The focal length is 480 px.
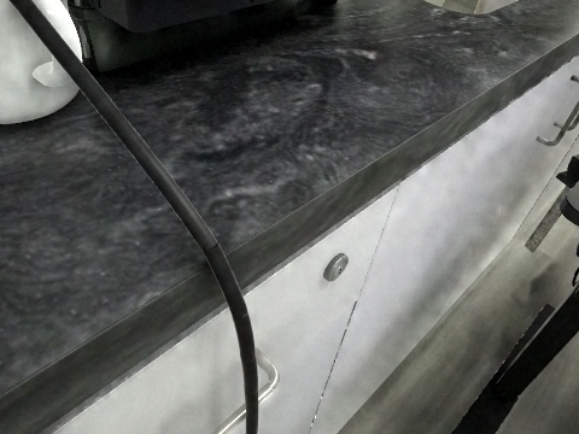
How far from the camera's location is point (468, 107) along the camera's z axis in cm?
37.0

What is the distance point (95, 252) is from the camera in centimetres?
21.6

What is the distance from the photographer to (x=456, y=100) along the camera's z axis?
14.31 inches

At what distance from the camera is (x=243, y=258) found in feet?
0.781

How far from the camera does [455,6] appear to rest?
3.174ft

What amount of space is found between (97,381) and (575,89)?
2.647ft

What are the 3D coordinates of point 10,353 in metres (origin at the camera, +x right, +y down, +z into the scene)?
(-0.104, 0.051, 0.177)

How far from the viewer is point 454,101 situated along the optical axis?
36.2 centimetres

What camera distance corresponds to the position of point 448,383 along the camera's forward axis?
45.50 inches

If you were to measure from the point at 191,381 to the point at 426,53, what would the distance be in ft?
1.089

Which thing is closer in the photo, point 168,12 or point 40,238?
point 40,238

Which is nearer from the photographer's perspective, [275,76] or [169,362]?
[169,362]

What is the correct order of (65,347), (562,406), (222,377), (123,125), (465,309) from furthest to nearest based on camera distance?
1. (465,309)
2. (562,406)
3. (222,377)
4. (123,125)
5. (65,347)

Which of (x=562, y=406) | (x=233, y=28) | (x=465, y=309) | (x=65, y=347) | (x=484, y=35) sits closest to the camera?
(x=65, y=347)

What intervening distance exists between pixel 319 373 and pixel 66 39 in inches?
16.64

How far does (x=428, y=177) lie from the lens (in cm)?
41.9

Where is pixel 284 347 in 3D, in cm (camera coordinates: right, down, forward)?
(-0.4, 10.6, 38.3)

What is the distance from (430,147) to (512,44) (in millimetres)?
194

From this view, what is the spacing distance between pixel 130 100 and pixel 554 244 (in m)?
1.608

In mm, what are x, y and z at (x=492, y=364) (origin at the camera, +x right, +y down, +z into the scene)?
(519, 377, 1210)

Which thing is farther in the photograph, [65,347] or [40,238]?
[40,238]

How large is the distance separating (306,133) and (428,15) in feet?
0.908

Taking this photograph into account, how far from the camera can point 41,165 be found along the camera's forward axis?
254 millimetres
